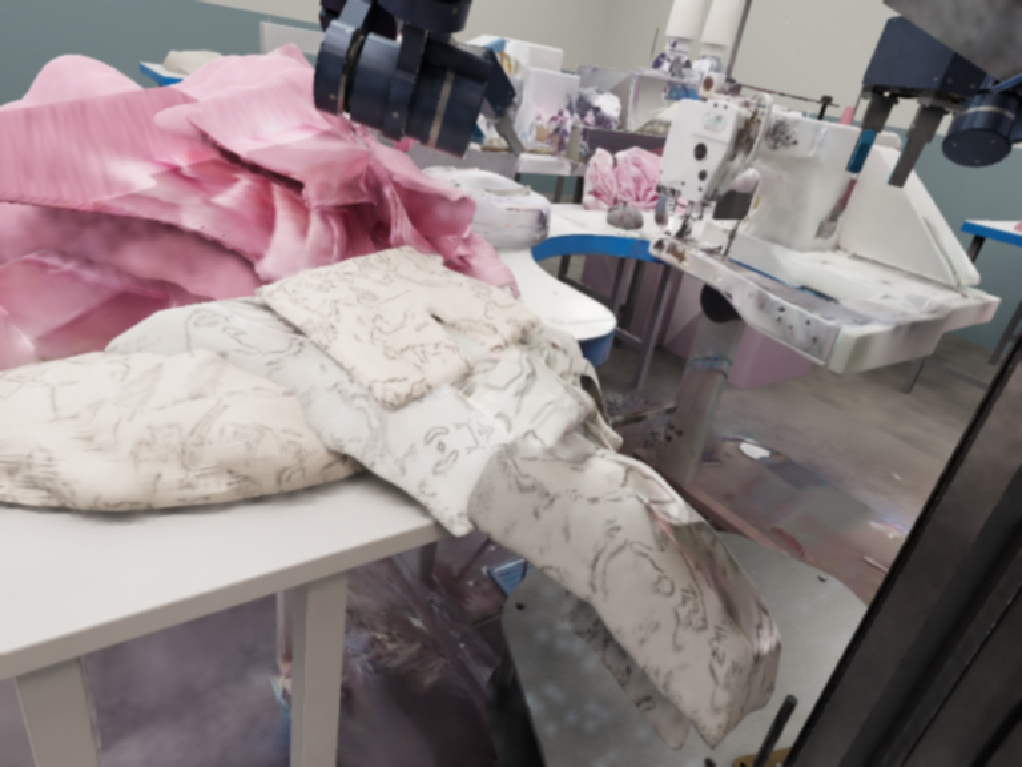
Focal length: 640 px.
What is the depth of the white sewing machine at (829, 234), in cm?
99.8
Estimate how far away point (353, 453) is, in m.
0.453
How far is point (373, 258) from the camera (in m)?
0.598
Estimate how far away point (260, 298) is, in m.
0.534
